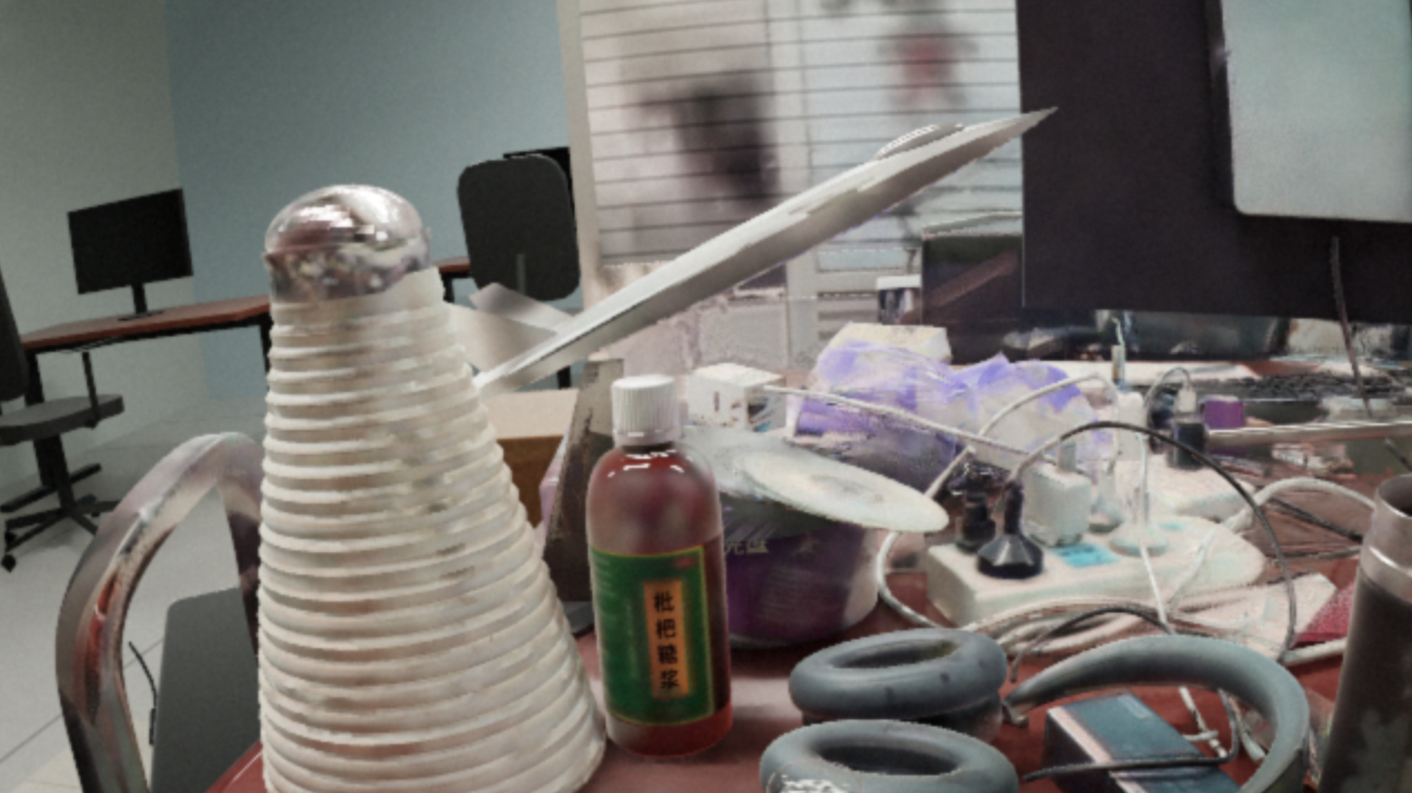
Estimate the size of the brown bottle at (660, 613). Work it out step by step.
True span ≈ 14.2 cm
Edges: (648, 445), (672, 757)
Span in the image = √((672 − 648)² + (757 − 445)²) = 313 px
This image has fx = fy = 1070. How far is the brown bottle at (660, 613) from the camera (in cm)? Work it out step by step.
Distance = focal length × true span ÷ span in the image = 1070 × 14.2 ÷ 313 = 48.5 cm
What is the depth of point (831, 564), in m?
0.588
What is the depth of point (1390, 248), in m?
0.756
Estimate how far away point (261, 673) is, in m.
0.452
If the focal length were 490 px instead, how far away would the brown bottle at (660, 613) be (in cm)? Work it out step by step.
Distance = focal length × true span ÷ span in the image = 490 × 14.2 ÷ 313 = 22.2 cm
